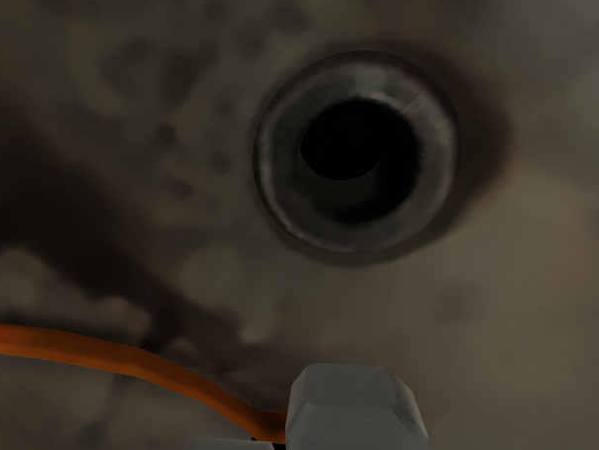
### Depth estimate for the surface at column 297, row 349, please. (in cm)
The depth is 16.2 cm.

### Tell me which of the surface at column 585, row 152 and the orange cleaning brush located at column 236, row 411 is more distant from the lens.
The orange cleaning brush located at column 236, row 411 sits farther back.

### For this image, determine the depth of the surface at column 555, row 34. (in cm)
It's roughly 10.9 cm from the lens.

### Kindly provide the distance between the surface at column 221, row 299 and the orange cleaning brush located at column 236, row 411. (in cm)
Straight line: 3.9 cm.

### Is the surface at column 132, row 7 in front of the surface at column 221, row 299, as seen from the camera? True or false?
true

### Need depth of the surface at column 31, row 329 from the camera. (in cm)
It's roughly 14.2 cm from the lens.

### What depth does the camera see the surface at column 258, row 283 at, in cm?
Close to 15.3 cm.

